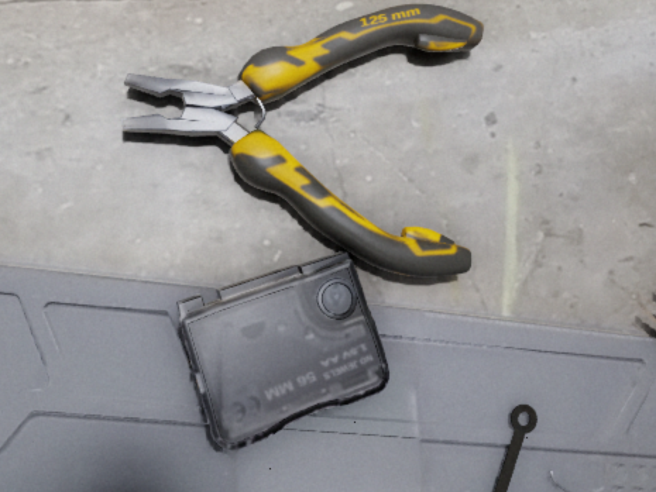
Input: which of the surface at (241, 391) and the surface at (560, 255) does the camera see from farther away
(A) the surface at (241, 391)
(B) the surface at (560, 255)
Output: B
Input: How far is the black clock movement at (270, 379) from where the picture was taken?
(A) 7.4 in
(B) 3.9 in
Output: A
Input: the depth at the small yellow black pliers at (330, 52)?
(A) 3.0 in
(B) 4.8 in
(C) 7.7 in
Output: C
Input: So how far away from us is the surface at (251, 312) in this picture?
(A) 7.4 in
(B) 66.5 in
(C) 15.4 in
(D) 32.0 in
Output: A
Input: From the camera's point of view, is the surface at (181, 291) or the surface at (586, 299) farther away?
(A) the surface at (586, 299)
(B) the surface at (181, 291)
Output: A
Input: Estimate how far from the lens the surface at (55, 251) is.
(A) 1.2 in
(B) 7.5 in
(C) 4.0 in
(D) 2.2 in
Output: B
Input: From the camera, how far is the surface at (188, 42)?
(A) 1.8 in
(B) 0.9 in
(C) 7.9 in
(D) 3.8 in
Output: C
